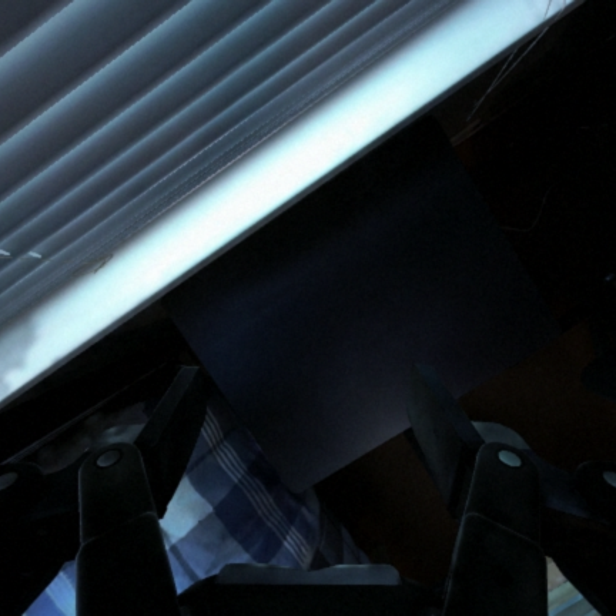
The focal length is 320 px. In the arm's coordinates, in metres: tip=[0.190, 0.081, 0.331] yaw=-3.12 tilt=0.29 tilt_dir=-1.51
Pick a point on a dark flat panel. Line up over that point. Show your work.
Dark flat panel: at (307, 354)
Spot straight below the gripper: (307, 301)
Gap right in the picture ~ 0.000 m
Gap up in the picture ~ -0.081 m
Picture right, in the arm's axes = (cos(yaw), sin(yaw)) = (cos(-3.12), sin(-3.12)) = (-1.000, -0.022)
Picture up, in the arm's axes = (-sin(yaw), cos(yaw)) = (0.022, -1.000)
Move = gap right * picture right + gap up * picture up = 0.000 * (-1.000, -0.022) + (-0.081) * (0.022, -1.000) = (-0.002, 0.081) m
Goal = tip + move = (0.190, 0.081) + (-0.002, 0.081) = (0.188, 0.162) m
Distance to move = sqrt((-0.002)**2 + 0.081**2) = 0.081 m
Lined up before moving (within 0.02 m)? 0.081 >= 0.02, so no
